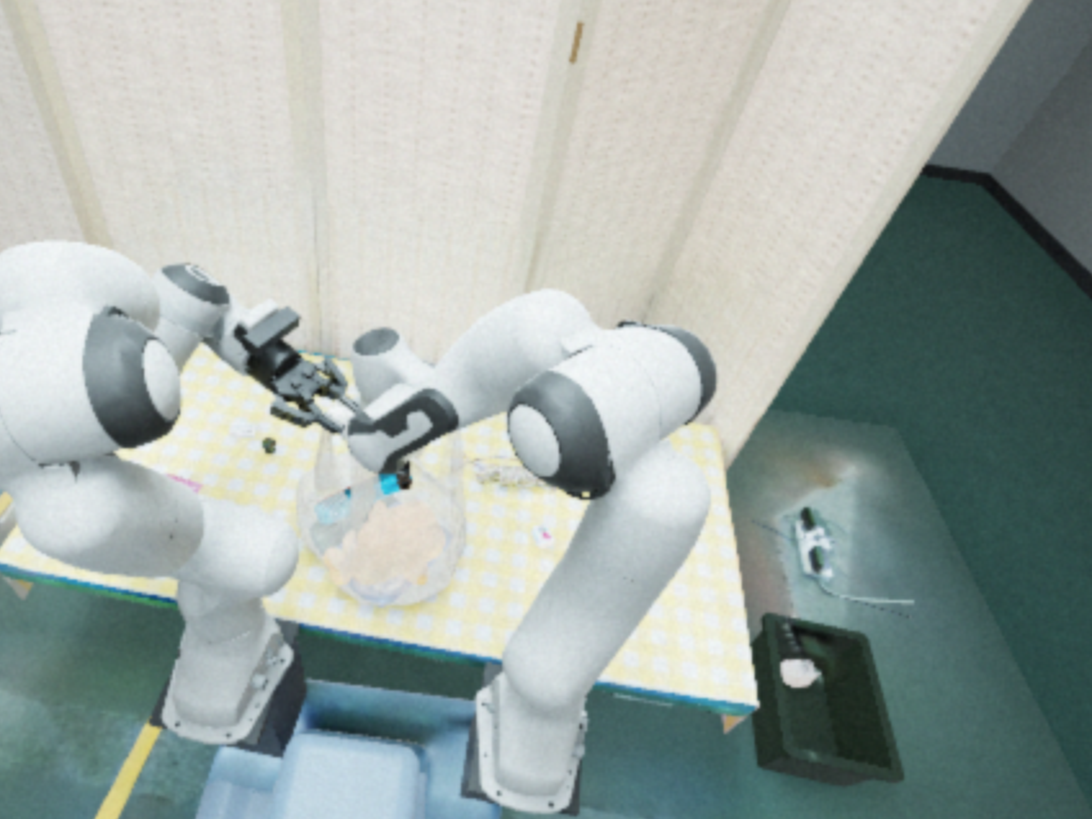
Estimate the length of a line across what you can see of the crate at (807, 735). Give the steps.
Physical size ≈ 41.5 cm
Opposite edges: (823, 623), (829, 782)
Size in pixels = √((829 - 823)² + (782 - 623)²) = 159 px
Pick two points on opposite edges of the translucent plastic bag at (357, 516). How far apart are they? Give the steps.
Physical size ≈ 31.0 cm
Opposite edges: (296, 516), (466, 516)
Size in pixels = 466 - 296 = 170 px
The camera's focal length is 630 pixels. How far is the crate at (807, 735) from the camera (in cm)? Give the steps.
Depth = focal length × physical size / size in pixels = 630 × 41.5 / 159 = 164.4 cm
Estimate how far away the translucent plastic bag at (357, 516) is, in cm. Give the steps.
Depth = focal length × physical size / size in pixels = 630 × 31.0 / 170 = 114.9 cm
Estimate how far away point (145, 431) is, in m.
0.506
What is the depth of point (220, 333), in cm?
92.2
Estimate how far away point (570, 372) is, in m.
0.545
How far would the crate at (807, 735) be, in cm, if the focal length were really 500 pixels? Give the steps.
Depth = focal length × physical size / size in pixels = 500 × 41.5 / 159 = 130.5 cm
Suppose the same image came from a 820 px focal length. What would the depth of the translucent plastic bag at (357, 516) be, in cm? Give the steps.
Depth = focal length × physical size / size in pixels = 820 × 31.0 / 170 = 149.5 cm
